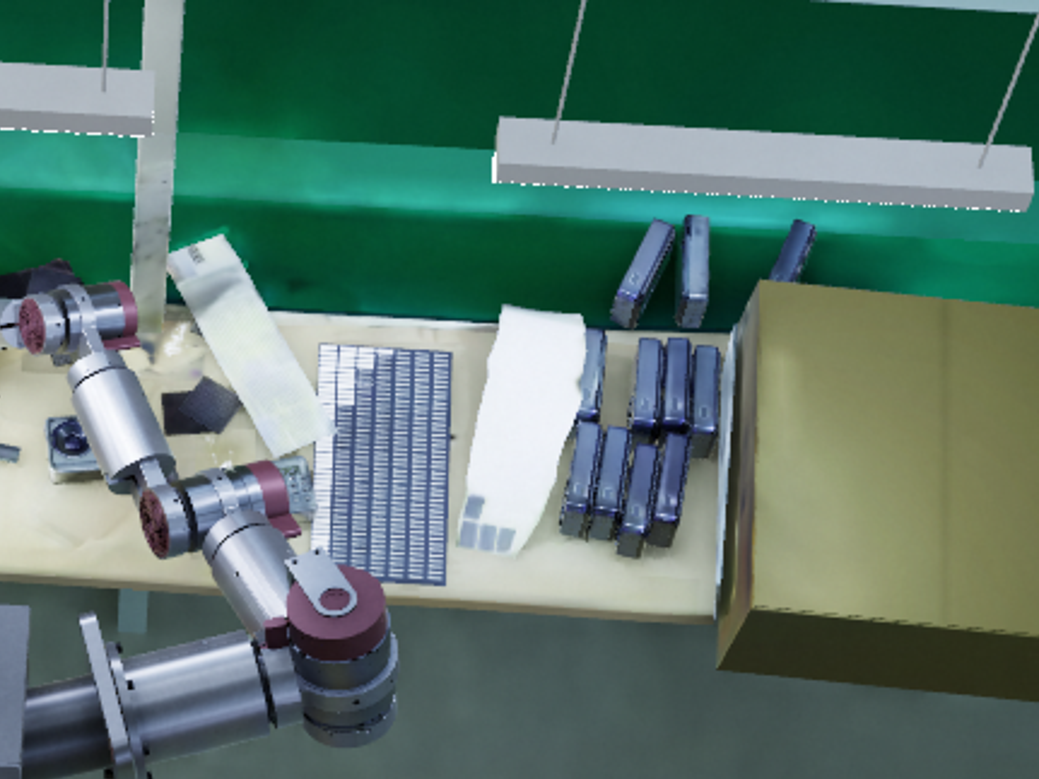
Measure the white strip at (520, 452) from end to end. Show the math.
True span ≈ 27.9 cm
Endpoints: (500, 554), (548, 311)
Span in pixels = √((548 − 500)² + (554 − 311)²) = 248 px
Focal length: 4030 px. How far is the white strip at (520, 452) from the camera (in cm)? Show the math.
Distance = focal length × true span ÷ span in pixels = 4030 × 27.9 ÷ 248 = 453.4 cm
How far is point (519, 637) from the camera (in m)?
5.187
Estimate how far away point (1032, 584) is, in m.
4.198
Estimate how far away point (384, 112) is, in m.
4.615
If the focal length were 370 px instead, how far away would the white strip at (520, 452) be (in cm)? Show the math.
Distance = focal length × true span ÷ span in pixels = 370 × 27.9 ÷ 248 = 41.6 cm
